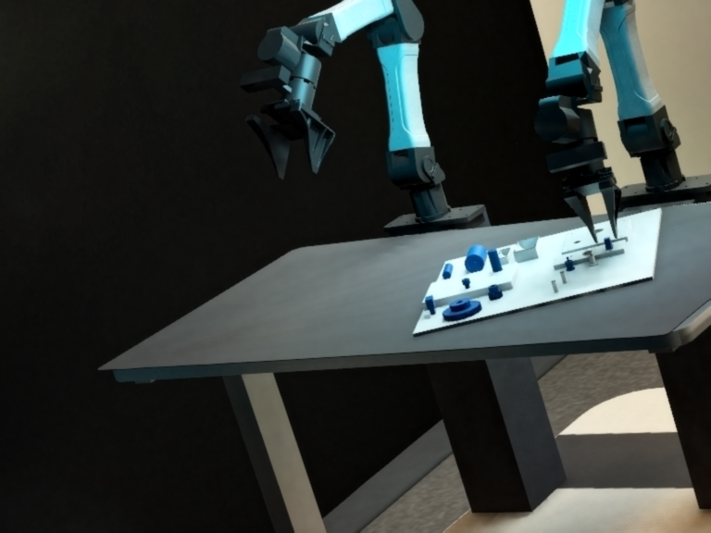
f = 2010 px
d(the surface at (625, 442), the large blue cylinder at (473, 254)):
85 cm
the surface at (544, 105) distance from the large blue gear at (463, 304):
34 cm
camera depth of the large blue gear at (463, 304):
314 cm
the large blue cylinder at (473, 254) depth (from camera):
336 cm
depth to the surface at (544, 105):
315 cm
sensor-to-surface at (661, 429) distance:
405 cm
